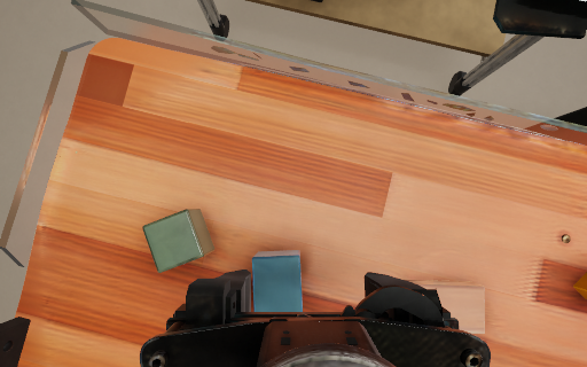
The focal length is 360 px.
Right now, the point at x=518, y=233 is 16 centimeters from the gripper tips.
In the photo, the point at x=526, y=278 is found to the right of the gripper.
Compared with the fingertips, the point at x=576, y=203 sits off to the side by 18 centimeters to the right.
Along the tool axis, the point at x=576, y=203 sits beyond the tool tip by 7 centimeters.
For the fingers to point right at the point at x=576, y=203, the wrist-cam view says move up.
